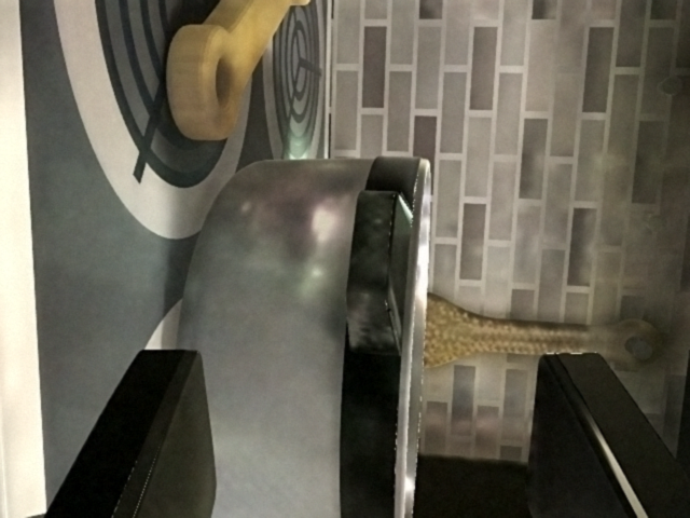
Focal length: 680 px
**Question:** I need to know: is the wooden spoon near (210,101) over 0.25 meters from the camera? Answer in JSON.
**Answer:** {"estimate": false}

**Question:** Is the spot at (253,242) more than 0.2 meters from where the picture was taken? Answer in JSON.
**Answer:** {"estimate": false}

**Question:** Give me the depth of the spot at (526,344). Use m. Answer in JSON.
**Answer:** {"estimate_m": 0.365}

**Question:** Give me the direct distance from the spot at (305,217) to the wooden spoon near (210,101). Use m. Answer in JSON.
**Answer:** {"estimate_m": 0.036}

**Question:** how far behind the spot at (139,368), depth-wise, is the spot at (359,357), in m? Answer in JSON.
**Answer:** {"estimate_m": 0.080}

